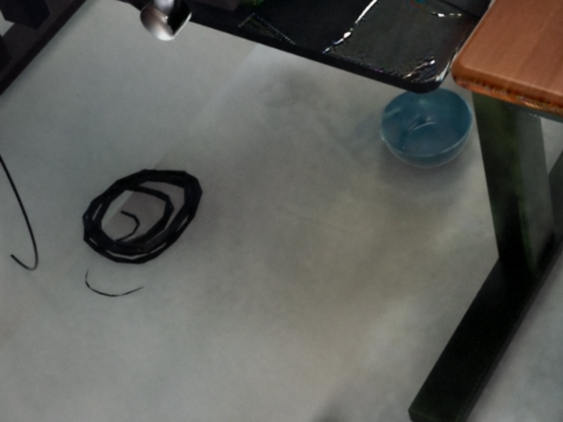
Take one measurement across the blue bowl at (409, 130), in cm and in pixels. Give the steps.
Real size: about 14.1 cm
Opposite edges: (380, 134), (471, 122)
Apparent size = sqrt((471 - 380)^2 + (134 - 122)^2) = 92 px
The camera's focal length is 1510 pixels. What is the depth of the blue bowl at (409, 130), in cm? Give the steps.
Depth = focal length * real size / apparent size = 1510 * 14.1 / 92 = 231.4 cm
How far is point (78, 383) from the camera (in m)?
2.154
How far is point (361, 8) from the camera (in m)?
1.525
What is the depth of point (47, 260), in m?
2.321
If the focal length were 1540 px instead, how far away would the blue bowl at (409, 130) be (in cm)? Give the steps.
Depth = focal length * real size / apparent size = 1540 * 14.1 / 92 = 236.0 cm
